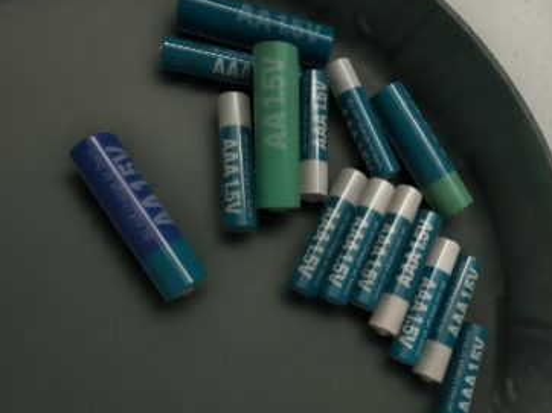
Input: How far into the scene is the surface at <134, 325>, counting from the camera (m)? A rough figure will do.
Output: about 0.14 meters
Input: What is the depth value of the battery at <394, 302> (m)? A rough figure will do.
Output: about 0.14 meters
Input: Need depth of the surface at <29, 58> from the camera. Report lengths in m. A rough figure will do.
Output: about 0.16 meters
